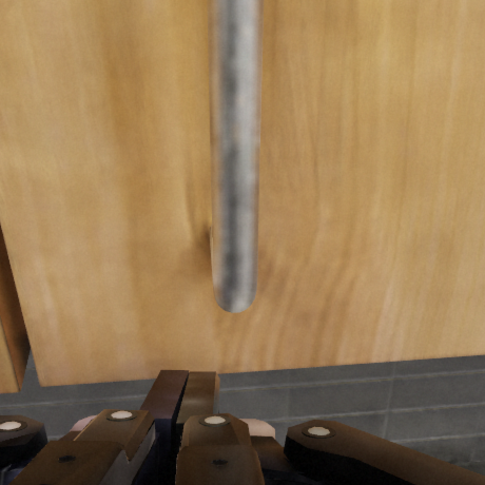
Query: Tell me how far the end effector's fingertips are from the spot at pixel 298,357. Give it in cm.
Result: Estimated at 3.6 centimeters.
Query: How far would my fingertips travel in a straight line to get to the spot at pixel 277,355? Give it in cm.
Result: 3.2 centimeters in a straight line.
